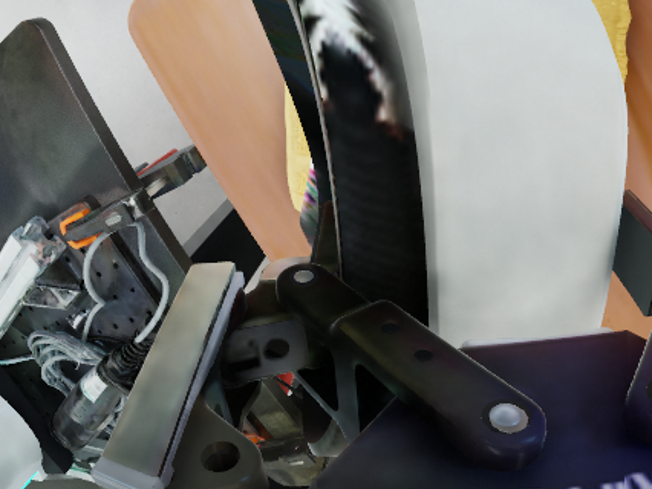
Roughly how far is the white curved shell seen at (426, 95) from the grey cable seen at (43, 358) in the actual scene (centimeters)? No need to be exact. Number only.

55

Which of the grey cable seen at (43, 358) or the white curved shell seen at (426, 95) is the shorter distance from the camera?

white curved shell

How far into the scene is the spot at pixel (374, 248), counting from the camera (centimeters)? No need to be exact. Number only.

12

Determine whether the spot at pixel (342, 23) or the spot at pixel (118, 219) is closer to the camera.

spot at pixel (342, 23)

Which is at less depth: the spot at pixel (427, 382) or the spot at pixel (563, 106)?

spot at pixel (427, 382)

